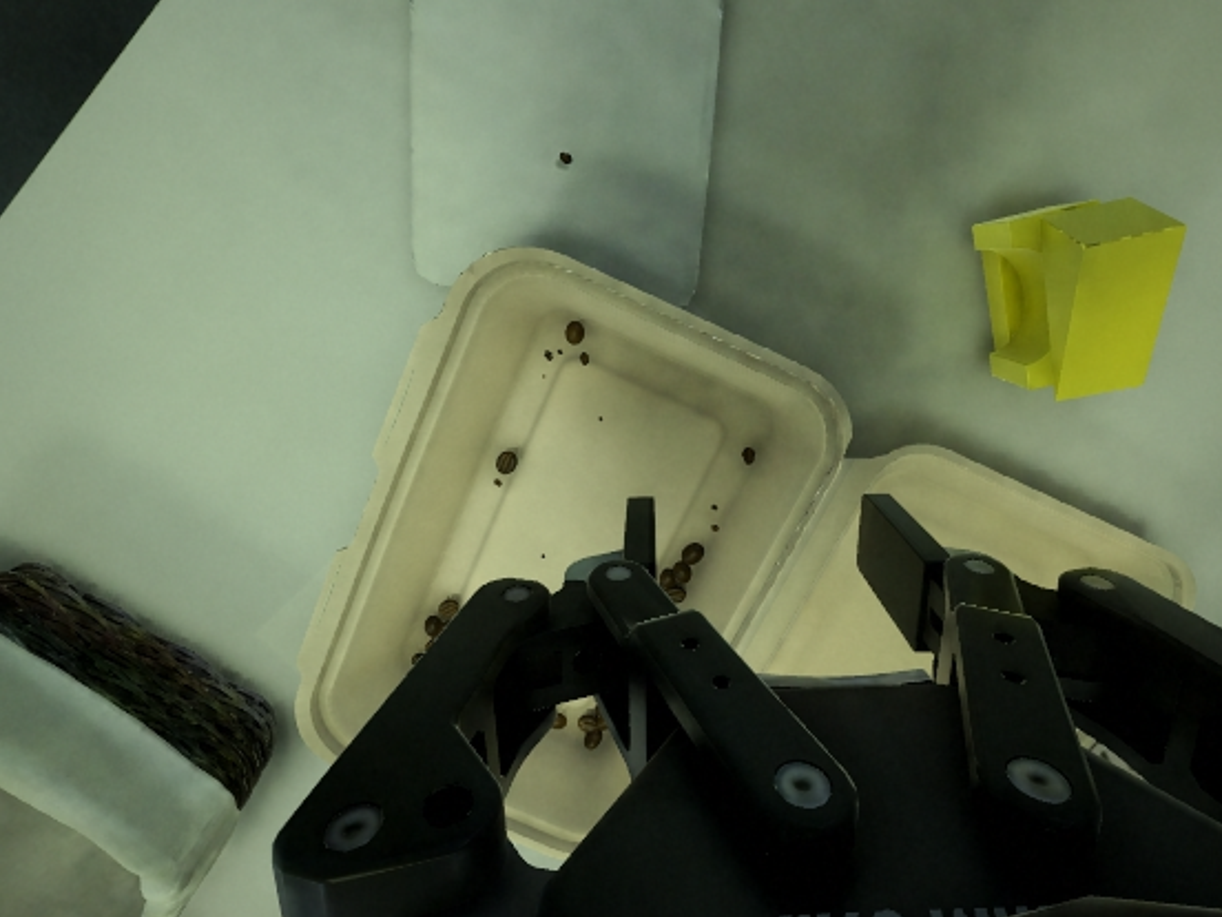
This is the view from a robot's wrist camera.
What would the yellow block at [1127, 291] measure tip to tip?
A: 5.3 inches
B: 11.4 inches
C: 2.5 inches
C
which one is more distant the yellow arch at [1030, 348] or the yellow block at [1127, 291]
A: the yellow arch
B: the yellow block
A
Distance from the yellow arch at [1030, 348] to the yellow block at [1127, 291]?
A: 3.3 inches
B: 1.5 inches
B
